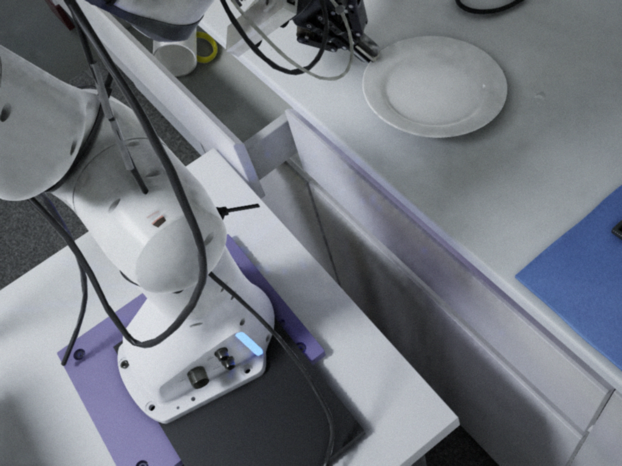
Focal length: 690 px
Check whether the distance from the camera to the white plate near (402, 89) is below 200 centimeters. Write 1 for yes and 0 for no.
Answer:
1
how much behind the black power cable near (503, 7) is the spot at pixel (416, 332)
I need it in cm.
Answer:
28.5 centimeters.
When you look at this photo, can you tell me which of the two, the spot at pixel (172, 287) or the spot at pixel (465, 201), is positioned farther away from the camera that took it?
Answer:
The spot at pixel (465, 201).
Which has the larger depth value, the spot at pixel (331, 434) or the spot at pixel (158, 273)?
Answer:
The spot at pixel (331, 434).
Depth reading at the spot at pixel (100, 320), in cm?
Answer:
101.8 centimeters.
Let me know the depth of the spot at pixel (359, 385). I need it in cm.
Answer:
89.0 centimeters.
